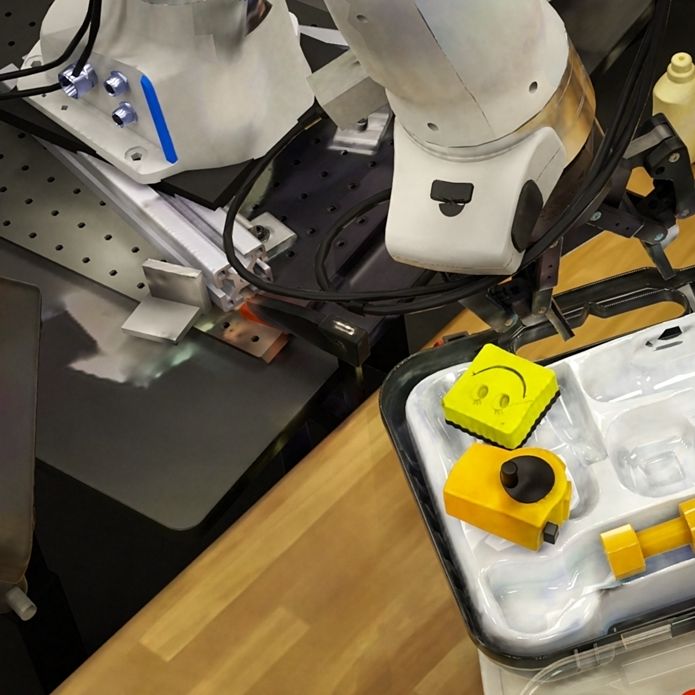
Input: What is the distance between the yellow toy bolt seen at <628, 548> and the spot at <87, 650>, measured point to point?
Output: 92 cm
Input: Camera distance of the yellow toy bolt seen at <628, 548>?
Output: 124 cm
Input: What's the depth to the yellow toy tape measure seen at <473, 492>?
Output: 124 cm
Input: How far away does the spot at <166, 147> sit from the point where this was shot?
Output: 158 cm
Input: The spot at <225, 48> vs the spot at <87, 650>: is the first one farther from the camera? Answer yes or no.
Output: No
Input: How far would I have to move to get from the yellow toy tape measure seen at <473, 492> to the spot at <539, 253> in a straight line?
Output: 23 cm
